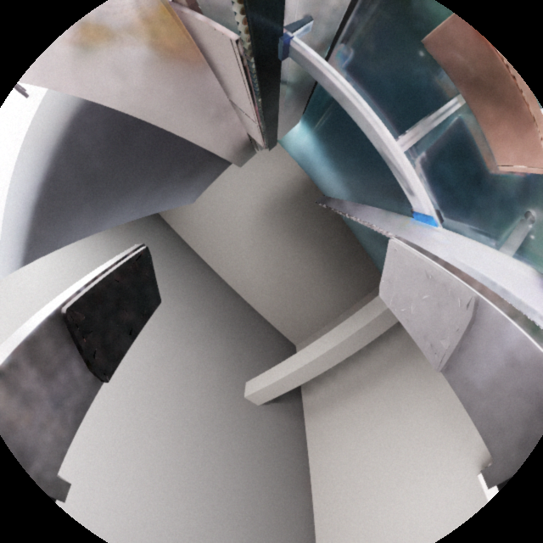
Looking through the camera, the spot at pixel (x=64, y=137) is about 42 cm away.
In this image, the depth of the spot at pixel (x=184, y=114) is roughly 81 cm.
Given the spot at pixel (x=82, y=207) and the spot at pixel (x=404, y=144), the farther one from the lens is the spot at pixel (x=82, y=207).
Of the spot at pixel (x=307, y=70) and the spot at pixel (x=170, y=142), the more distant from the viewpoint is the spot at pixel (x=170, y=142).
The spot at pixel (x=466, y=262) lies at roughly 37 cm from the camera.
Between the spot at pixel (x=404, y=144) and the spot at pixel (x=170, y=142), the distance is 134 cm.
